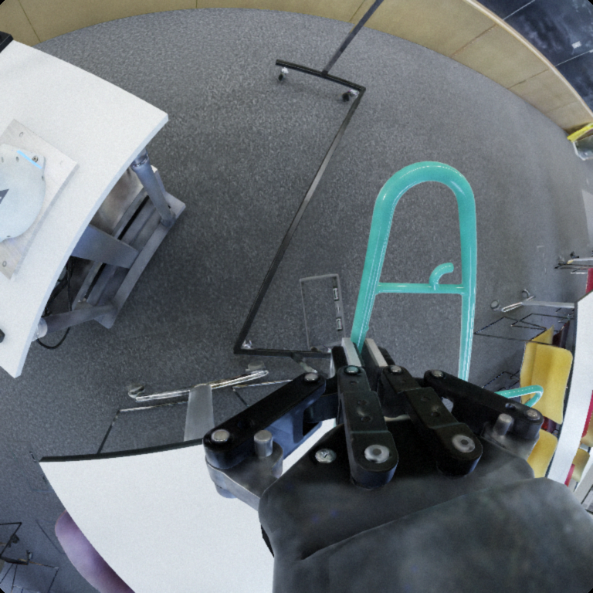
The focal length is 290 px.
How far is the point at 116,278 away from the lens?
1.00m

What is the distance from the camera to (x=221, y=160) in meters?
1.17

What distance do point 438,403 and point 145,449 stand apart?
0.59 meters

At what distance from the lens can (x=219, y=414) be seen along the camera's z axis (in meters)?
1.22

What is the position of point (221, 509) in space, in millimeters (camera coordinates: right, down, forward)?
(-168, 474, 500)

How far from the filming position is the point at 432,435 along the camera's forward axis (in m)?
0.07

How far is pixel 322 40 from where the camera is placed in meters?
1.29

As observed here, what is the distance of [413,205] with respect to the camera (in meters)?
1.50

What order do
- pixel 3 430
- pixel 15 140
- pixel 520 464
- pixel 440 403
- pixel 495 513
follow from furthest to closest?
pixel 3 430 > pixel 15 140 > pixel 440 403 > pixel 520 464 > pixel 495 513

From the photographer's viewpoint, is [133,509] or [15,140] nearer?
[15,140]

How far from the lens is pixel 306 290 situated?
1.32m

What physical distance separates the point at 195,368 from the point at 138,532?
30.76 inches

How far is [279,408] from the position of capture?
0.310 ft

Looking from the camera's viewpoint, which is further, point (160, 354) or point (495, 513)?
point (160, 354)

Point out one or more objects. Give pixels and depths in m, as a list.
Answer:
- dark metal bar (241,341): 1.083 m
- green hanger (443,170): 0.092 m

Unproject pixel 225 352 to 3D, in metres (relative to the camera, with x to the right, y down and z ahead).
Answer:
(-0.314, 0.246, 1.217)

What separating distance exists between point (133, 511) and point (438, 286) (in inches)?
28.33

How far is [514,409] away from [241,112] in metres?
1.49
